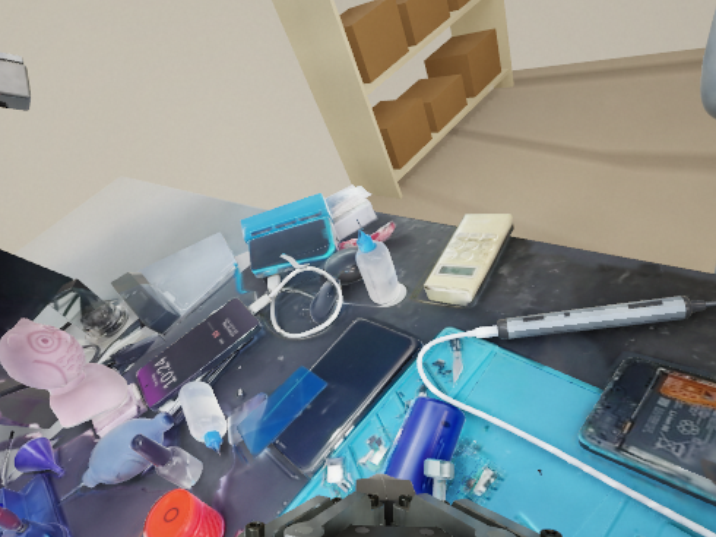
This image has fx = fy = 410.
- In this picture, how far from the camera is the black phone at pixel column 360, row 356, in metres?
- 0.386 metres
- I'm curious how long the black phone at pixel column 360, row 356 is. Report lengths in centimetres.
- 14.8 centimetres
